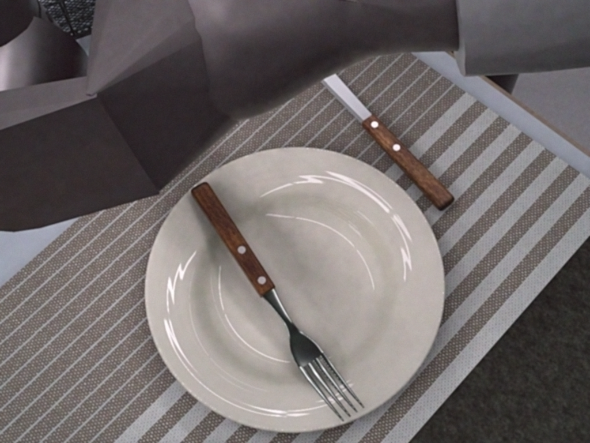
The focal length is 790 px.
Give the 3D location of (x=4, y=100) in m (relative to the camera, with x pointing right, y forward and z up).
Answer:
(-0.090, 0.246, 0.037)

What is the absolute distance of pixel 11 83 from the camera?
0.845ft

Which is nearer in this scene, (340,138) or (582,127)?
(340,138)

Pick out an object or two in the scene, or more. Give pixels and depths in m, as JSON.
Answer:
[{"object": "steak knife", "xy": [380, 137], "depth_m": 0.639}, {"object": "fork", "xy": [261, 282], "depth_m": 0.570}]

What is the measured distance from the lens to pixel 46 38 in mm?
275

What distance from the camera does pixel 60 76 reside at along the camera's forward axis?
27.2 cm

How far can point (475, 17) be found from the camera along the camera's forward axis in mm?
245

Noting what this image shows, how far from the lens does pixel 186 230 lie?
0.60 meters

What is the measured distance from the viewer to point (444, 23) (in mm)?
258

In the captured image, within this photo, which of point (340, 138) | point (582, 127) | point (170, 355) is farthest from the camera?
point (582, 127)

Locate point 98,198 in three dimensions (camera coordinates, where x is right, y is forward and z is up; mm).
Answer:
(-68, 275, 8)

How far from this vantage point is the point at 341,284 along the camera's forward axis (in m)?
0.60

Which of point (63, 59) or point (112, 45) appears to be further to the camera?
point (63, 59)

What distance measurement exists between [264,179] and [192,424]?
189 millimetres

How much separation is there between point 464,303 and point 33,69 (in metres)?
0.41

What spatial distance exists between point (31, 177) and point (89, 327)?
13.95 inches

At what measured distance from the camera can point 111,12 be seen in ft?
0.83

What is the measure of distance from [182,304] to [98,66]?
1.146 feet
